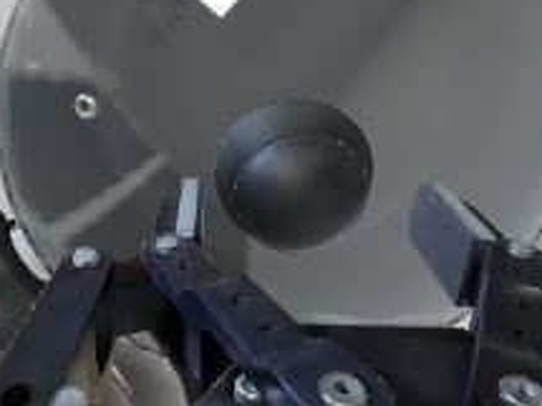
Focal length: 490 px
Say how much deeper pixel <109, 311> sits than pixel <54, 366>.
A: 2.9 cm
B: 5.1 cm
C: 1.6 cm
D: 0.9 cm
A
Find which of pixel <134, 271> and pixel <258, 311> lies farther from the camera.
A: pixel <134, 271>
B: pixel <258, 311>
A
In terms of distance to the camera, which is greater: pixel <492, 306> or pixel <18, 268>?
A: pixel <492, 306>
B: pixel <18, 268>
B
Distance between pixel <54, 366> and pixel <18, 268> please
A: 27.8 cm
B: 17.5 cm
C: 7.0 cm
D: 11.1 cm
B
